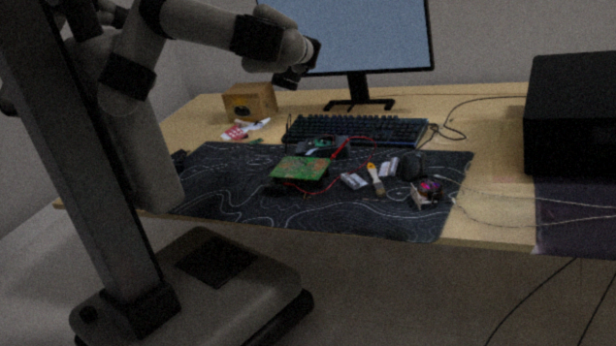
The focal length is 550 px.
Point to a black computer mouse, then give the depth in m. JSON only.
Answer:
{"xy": [414, 171], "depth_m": 1.393}

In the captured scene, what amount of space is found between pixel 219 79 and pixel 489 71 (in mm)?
1397

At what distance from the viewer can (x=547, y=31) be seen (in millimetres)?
2190

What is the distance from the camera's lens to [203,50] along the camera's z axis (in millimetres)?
2928

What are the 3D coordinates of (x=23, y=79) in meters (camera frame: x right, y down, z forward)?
(-0.531, -0.174, 1.035)

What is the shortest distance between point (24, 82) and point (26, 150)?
1.348 metres

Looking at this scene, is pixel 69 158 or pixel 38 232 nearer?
pixel 69 158

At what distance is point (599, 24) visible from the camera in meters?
2.103

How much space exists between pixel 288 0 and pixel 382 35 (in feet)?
1.049

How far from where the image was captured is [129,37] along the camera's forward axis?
3.420ft

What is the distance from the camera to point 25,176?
7.345 ft

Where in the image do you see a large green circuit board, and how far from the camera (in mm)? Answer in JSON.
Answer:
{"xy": [308, 168], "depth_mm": 1469}

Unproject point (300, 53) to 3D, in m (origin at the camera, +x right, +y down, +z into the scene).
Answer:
(-0.014, -0.215, 0.997)

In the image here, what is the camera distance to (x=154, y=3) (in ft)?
3.328

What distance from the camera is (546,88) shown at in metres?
1.352

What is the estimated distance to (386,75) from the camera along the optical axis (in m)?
2.570

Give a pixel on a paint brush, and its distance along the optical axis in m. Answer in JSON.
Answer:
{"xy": [378, 184], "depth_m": 1.392}

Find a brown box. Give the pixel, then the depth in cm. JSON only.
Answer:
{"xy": [255, 107], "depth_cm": 190.9}

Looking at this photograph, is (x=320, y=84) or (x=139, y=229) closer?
(x=139, y=229)

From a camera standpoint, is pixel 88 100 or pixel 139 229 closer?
pixel 88 100

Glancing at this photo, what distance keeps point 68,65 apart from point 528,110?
997 mm
